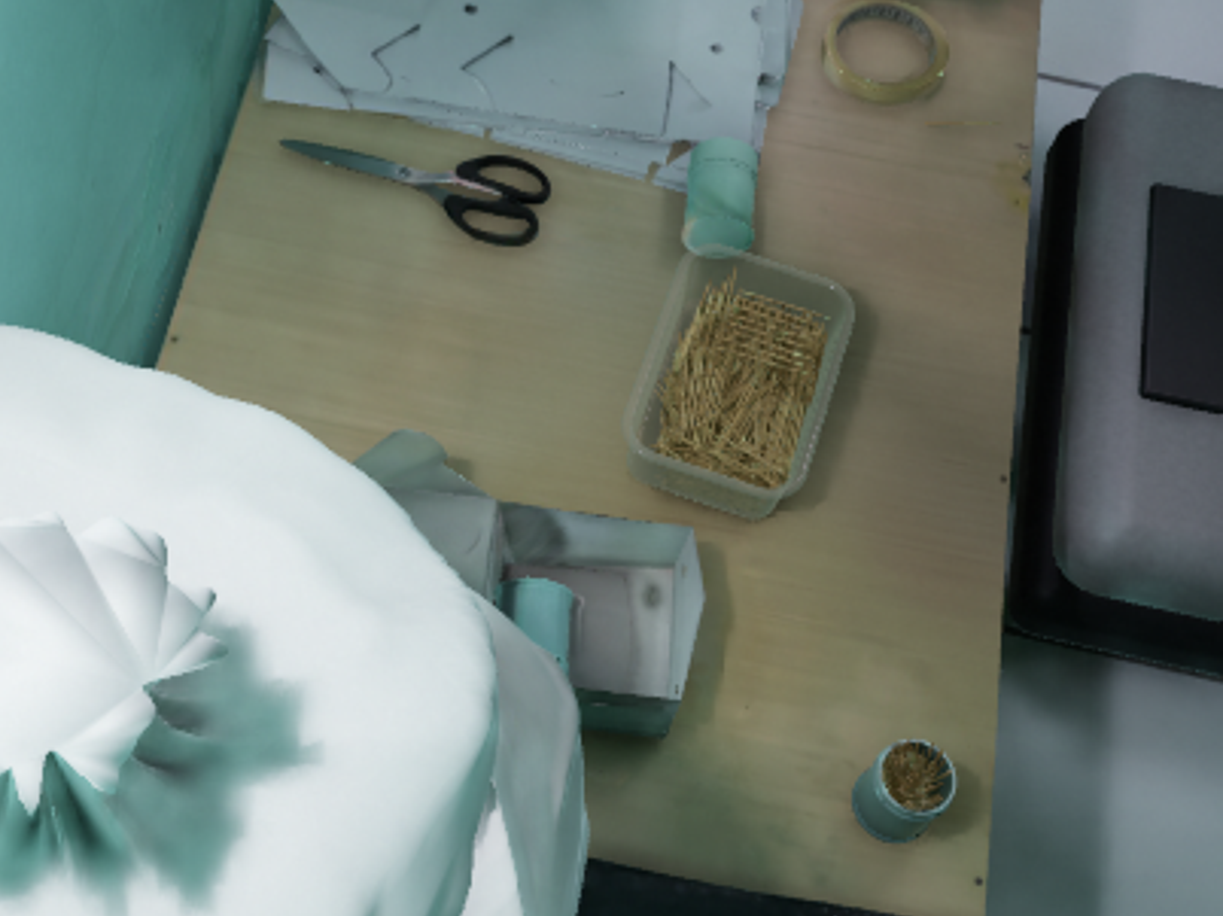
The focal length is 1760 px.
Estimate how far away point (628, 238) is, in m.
1.242
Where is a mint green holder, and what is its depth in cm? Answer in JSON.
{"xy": [731, 165], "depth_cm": 121.3}
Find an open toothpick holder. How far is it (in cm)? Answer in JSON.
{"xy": [889, 826], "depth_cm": 103.5}
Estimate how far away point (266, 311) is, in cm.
120.3
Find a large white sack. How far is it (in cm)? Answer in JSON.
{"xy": [19, 902], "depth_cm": 59.9}
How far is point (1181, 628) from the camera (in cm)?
132.8
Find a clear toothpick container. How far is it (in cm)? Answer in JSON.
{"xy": [667, 470], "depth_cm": 112.3}
